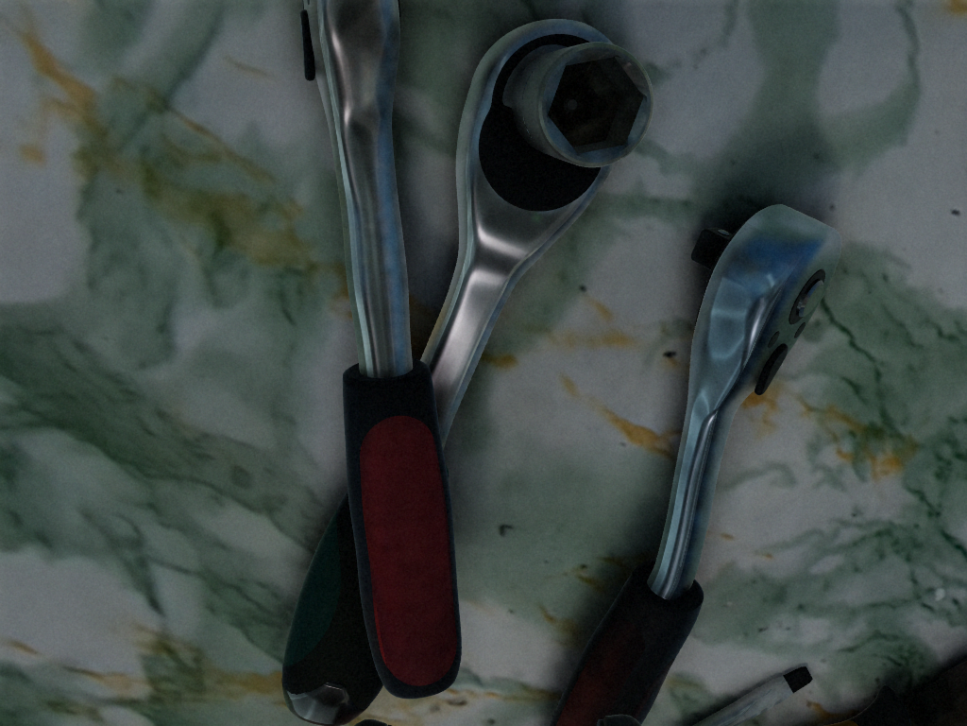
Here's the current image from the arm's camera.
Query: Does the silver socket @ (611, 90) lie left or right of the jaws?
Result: right
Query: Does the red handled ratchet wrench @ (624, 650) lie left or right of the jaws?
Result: right
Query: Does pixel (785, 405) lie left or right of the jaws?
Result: right
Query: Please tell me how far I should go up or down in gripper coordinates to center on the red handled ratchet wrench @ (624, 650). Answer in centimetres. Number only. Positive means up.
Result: -5.9
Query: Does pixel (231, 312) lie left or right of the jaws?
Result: left
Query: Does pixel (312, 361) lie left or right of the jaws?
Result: left
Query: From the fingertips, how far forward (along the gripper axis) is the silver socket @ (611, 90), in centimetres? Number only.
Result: 7.4
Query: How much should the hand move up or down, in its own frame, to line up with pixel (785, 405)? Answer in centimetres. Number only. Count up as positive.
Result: -1.6
